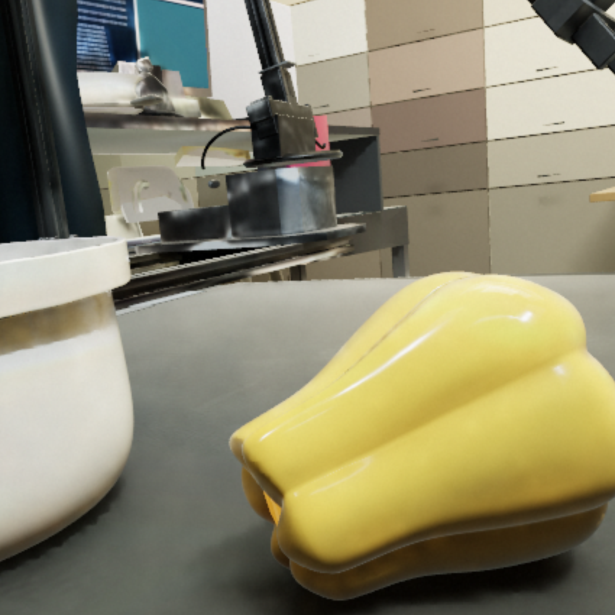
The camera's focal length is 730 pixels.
lens-to-spot at column 591, row 365 distance: 10.9 cm
lens-to-spot at column 274, row 117 distance: 71.1 cm
lens-to-spot at column 26, row 75 distance: 64.7 cm
lens-to-spot at column 5, row 80 distance: 67.8 cm
lens-to-spot at column 404, row 537 distance: 10.5 cm
